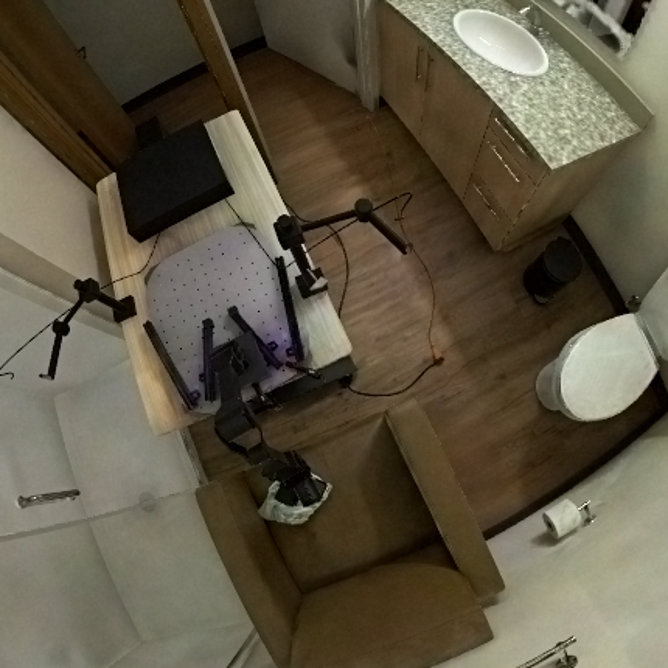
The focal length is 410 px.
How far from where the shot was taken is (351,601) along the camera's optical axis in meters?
1.081

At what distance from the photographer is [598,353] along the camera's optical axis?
4.463 ft

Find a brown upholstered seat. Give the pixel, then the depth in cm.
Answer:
(398, 555), 129.5 cm

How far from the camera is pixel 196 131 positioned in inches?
52.02

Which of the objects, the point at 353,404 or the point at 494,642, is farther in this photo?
the point at 353,404

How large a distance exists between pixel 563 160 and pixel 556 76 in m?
0.450

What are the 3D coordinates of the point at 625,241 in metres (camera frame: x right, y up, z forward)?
(1.390, 0.406, 1.544)

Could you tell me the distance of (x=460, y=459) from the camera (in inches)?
69.65

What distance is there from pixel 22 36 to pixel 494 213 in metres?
2.085

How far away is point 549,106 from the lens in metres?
1.163

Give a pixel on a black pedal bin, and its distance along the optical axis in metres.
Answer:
(566, 267), 1.615 metres

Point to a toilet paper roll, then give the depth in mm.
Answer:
(564, 519), 1168 mm

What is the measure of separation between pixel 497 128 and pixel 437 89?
0.421 meters

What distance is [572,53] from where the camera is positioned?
1.199 meters

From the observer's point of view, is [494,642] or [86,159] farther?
[86,159]

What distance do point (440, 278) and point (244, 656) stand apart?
1948 millimetres

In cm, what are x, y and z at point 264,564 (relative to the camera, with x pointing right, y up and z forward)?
(-21.4, -75.5, 116.2)

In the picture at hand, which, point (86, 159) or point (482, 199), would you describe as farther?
point (482, 199)

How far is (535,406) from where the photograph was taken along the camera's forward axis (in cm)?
178.2

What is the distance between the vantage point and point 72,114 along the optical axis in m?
1.263
